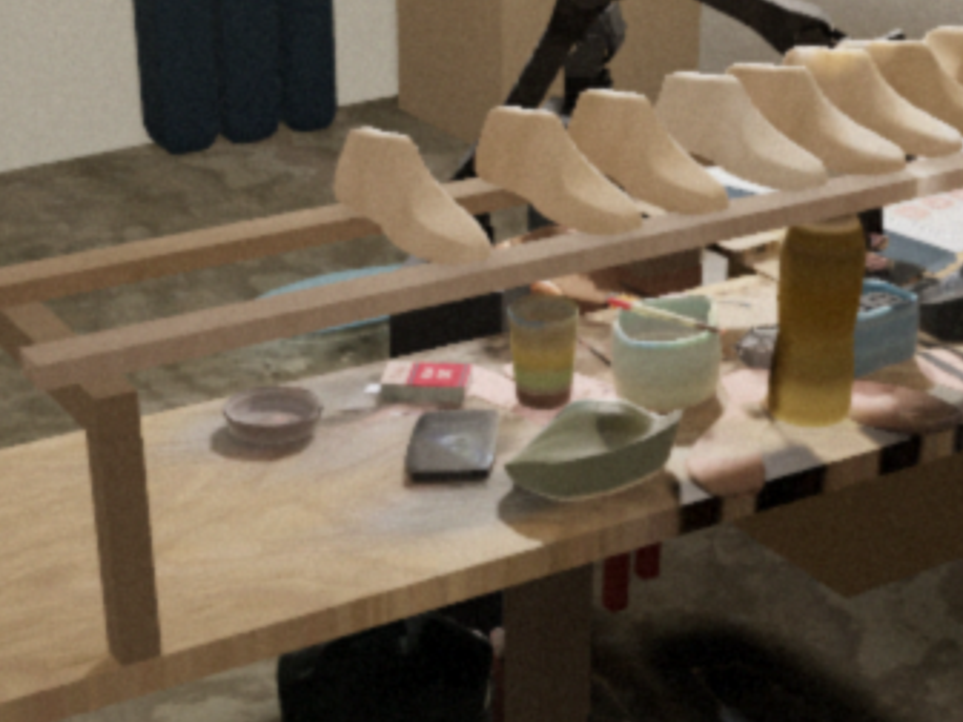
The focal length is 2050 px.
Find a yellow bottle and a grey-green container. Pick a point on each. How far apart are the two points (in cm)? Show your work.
Yellow bottle: at (812, 270), depth ≈ 197.1 cm
Grey-green container: at (606, 445), depth ≈ 189.2 cm
Gap across the image ≈ 26.6 cm
Depth gap = 197.1 − 189.2 = 7.9 cm
Total distance = √(gap across the image² + depth gap²) = √(26.6² + 7.9²) = 27.7 cm
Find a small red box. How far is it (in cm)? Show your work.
Pixel: (394, 379)
Edge pixels: (381, 380), (472, 383)
Apparent span = √((472 − 381)² + (383 − 380)²) = 91 px
Physical span ≈ 9.5 cm
Depth = focal length × physical span ÷ apparent span = 2050 × 9.5 ÷ 91 = 214.0 cm
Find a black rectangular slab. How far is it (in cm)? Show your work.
Pixel: (437, 451)
Edge pixels: (407, 446), (498, 446)
Apparent span = 498 − 407 = 91 px
Physical span ≈ 8.9 cm
Depth = focal length × physical span ÷ apparent span = 2050 × 8.9 ÷ 91 = 200.5 cm
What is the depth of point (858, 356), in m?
2.15
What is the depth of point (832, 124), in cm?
197.2
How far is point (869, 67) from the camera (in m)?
2.04
